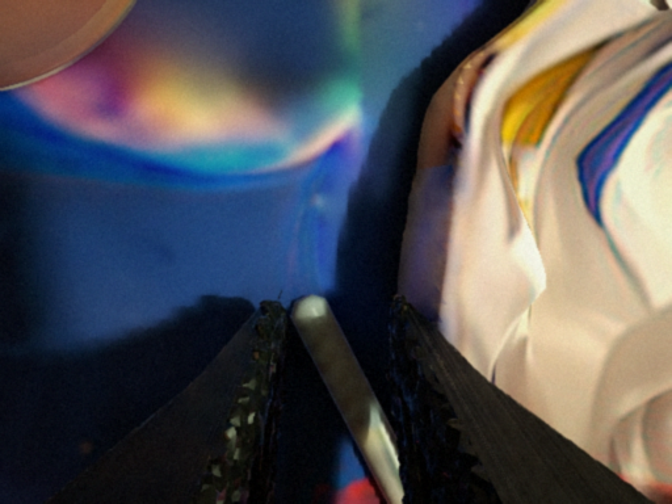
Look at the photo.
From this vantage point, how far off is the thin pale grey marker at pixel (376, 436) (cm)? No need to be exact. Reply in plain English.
In this image, the depth of the thin pale grey marker at pixel (376, 436) is roughly 11 centimeters.
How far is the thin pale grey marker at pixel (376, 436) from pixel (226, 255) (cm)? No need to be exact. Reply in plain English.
A straight line from the thin pale grey marker at pixel (376, 436) to pixel (226, 255) would be 6 centimeters long.
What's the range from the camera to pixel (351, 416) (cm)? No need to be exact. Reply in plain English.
The distance from the camera to pixel (351, 416) is 11 centimeters.
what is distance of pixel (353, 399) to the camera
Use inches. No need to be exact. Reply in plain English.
Pixel (353, 399) appears at a camera distance of 4 inches.
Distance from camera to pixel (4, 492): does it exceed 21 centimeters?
no
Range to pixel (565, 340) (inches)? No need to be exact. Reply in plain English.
In this image, the depth of pixel (565, 340) is roughly 4 inches.
